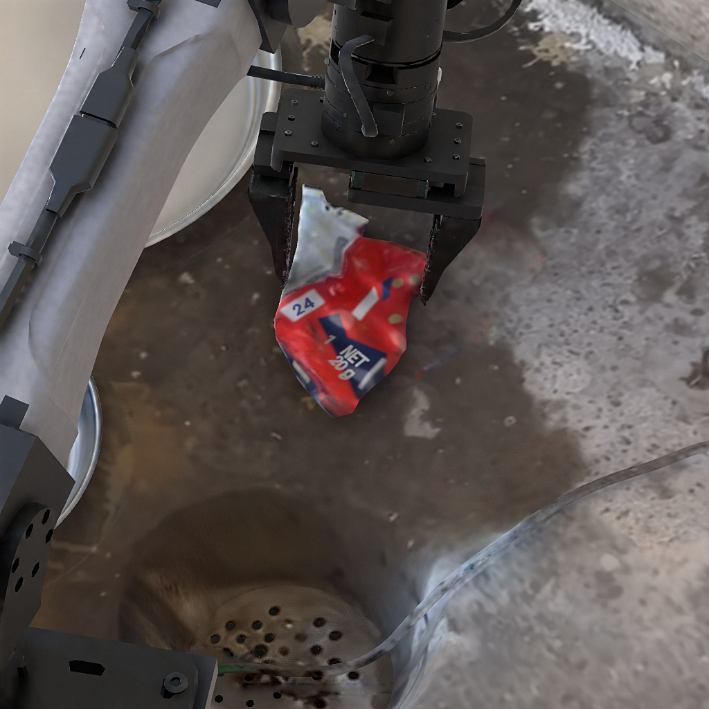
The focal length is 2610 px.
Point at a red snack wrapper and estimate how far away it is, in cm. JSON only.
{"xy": [344, 357], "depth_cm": 140.1}
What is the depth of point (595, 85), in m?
1.53
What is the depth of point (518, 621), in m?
1.34
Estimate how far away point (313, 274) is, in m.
1.43
